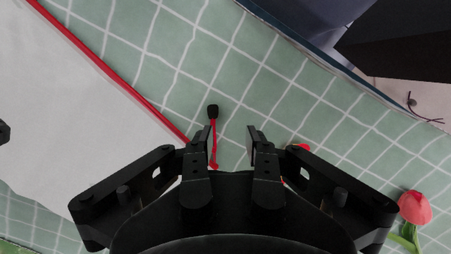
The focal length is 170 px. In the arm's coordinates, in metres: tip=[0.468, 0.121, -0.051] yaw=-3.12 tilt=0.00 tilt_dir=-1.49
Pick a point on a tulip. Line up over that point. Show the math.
Tulip: at (410, 212)
Spot straight below the gripper: (229, 120)
Offset right in the picture ≈ 0.236 m
Offset up in the picture ≈ -0.117 m
Picture right, in the arm's axes = (cos(yaw), sin(yaw)) = (cos(-3.12), sin(-3.12)) = (-1.000, -0.022)
Picture up, in the arm's axes = (-sin(yaw), cos(yaw)) = (0.022, -1.000)
Move = offset right × picture right + offset up × picture up = 0.236 × (-1.000, -0.022) + (-0.117) × (0.022, -1.000) = (-0.239, 0.112) m
Target = tip + move = (0.468, 0.121) + (-0.239, 0.112) = (0.229, 0.233) m
Length of the move = √((-0.239)² + 0.112²) = 0.264 m
Lined up already (within 0.02 m)? 0.264 ≥ 0.02, so no
